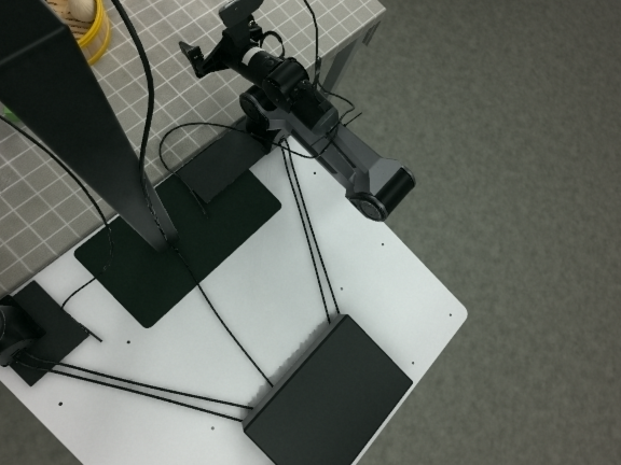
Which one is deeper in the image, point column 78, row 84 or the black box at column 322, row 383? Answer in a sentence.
That would be the black box at column 322, row 383.
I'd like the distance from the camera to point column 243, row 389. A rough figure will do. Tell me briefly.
Approximately 2 feet.
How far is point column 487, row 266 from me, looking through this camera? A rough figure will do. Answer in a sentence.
It's about 6 feet away.
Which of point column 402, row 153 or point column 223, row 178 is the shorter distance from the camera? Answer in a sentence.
Point column 223, row 178 is nearer.
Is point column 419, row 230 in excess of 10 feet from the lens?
no
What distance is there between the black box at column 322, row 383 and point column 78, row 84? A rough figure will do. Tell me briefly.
Around 2 feet.
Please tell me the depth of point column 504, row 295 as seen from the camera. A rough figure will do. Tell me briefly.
6 feet from the camera.
